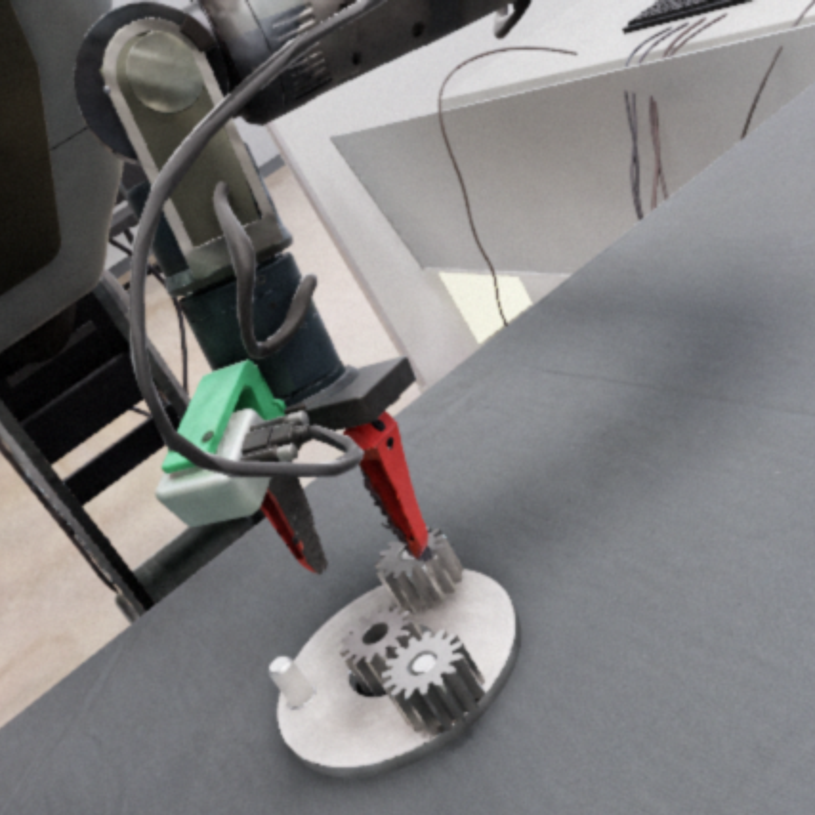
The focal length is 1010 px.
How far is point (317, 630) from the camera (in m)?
0.594
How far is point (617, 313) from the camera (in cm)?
73.7
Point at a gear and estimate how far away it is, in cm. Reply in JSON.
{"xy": [438, 703], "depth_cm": 45.3}
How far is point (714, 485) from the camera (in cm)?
52.1
